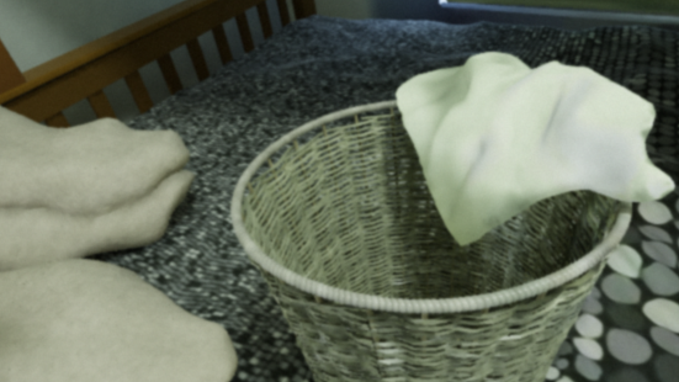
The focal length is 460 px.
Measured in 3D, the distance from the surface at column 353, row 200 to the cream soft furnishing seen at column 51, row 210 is 48 cm.
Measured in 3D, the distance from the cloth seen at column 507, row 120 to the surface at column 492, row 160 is 3 cm.
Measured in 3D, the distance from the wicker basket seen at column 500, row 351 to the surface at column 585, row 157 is 12 cm.
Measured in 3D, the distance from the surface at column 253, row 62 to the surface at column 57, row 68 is 49 cm.
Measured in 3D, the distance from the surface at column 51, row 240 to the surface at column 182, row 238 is 17 cm.
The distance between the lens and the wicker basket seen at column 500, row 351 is 26 cm.
